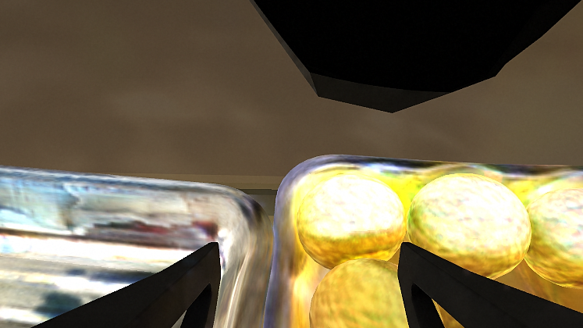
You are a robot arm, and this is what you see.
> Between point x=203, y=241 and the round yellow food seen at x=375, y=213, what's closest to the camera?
round yellow food seen at x=375, y=213
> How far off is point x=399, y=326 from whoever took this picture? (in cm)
13.6
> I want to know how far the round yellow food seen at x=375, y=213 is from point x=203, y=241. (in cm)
9.7
